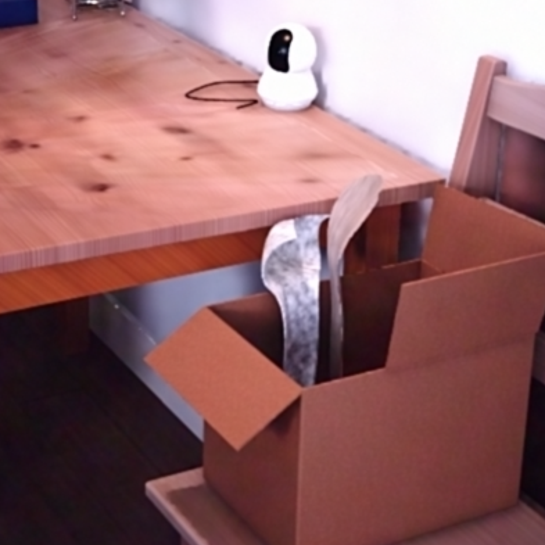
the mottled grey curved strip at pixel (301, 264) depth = 1.8 m
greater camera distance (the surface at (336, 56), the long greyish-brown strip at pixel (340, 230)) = the surface at (336, 56)
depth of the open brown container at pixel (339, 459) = 1.6 m
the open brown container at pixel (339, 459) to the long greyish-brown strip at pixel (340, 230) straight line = 0.3 m
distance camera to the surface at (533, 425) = 1.9 m
